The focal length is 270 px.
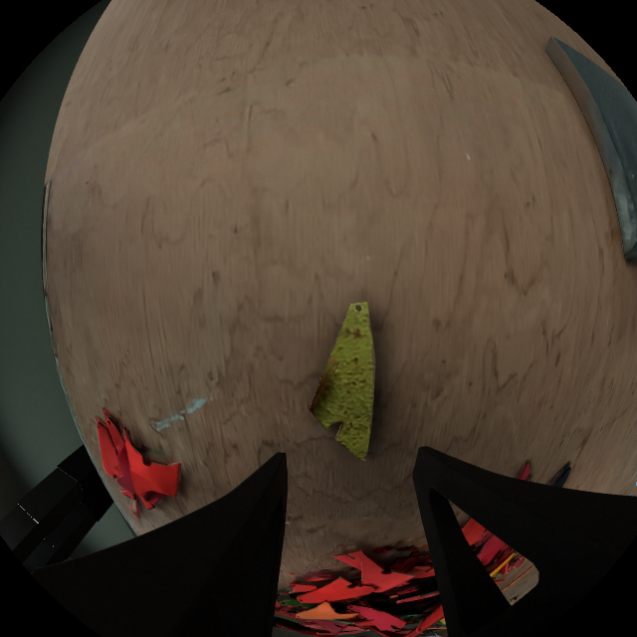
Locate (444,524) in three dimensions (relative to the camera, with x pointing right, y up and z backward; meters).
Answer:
(0.036, -0.059, -0.054)

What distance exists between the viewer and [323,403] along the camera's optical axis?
11.5cm

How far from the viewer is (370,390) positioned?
113 millimetres

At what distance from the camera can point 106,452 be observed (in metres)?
0.127

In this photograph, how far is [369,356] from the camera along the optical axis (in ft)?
0.363

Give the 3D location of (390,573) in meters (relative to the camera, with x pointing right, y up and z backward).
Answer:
(0.053, -0.187, -0.125)

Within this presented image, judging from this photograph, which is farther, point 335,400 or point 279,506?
point 335,400

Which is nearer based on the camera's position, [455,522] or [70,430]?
[455,522]

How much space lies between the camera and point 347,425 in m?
0.116

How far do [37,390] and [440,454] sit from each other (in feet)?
6.593

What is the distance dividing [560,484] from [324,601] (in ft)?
0.746

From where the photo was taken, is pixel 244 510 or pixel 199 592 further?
pixel 244 510

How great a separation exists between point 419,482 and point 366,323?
0.213 ft

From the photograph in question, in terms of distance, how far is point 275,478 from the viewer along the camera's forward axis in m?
0.055

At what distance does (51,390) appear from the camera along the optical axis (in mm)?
921

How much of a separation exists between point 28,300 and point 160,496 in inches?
66.53

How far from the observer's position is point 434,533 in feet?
0.175
